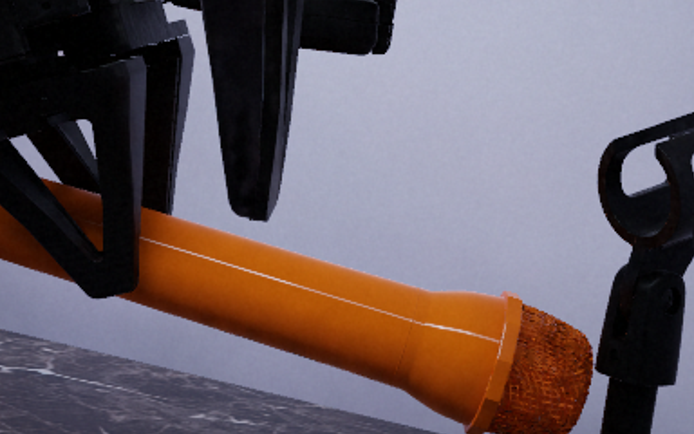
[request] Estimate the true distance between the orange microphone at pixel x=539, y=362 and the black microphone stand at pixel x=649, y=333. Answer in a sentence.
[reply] The orange microphone at pixel x=539, y=362 and the black microphone stand at pixel x=649, y=333 are 3.6 centimeters apart.
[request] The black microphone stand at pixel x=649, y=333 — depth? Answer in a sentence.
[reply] Measured from the camera, the black microphone stand at pixel x=649, y=333 is 31.7 centimeters away.
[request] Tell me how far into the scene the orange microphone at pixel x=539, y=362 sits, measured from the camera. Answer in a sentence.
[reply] In this image, the depth of the orange microphone at pixel x=539, y=362 is roughly 32.2 centimeters.
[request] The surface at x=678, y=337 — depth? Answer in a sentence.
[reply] The z-distance from the camera to the surface at x=678, y=337 is 32.4 centimeters.
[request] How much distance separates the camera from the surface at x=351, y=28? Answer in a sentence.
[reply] The distance from the camera to the surface at x=351, y=28 comes out to 30.0 centimeters.
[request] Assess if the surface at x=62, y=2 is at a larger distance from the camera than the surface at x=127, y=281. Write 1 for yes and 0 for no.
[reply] 0
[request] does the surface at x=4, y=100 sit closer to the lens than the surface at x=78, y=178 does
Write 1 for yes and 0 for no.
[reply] 1
